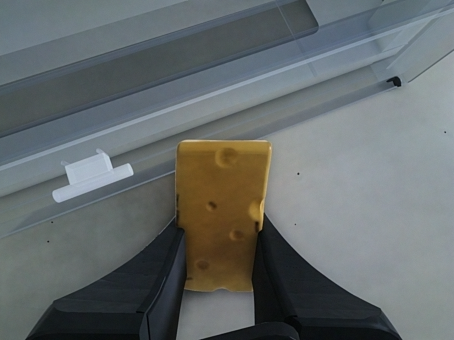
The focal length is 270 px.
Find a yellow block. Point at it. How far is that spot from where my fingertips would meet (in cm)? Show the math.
Where the fingertips would meet: pixel (220, 228), depth ≈ 12.6 cm
Yellow block: pixel (211, 204), depth ≈ 9.9 cm
Forward = object depth - fingertip depth = 9.9 - 12.6 = -2.7 cm
Right of the fingertips ≈ -0.3 cm
Down from the fingertips ≈ -1.5 cm
Total distance = sqrt(forward^2 + right^2 + down^2) = sqrt((-2.7)^2 + (-0.3)^2 + (-1.5)^2) = 3.1 cm
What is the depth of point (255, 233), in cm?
10.4
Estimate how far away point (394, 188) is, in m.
0.146
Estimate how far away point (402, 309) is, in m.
0.134
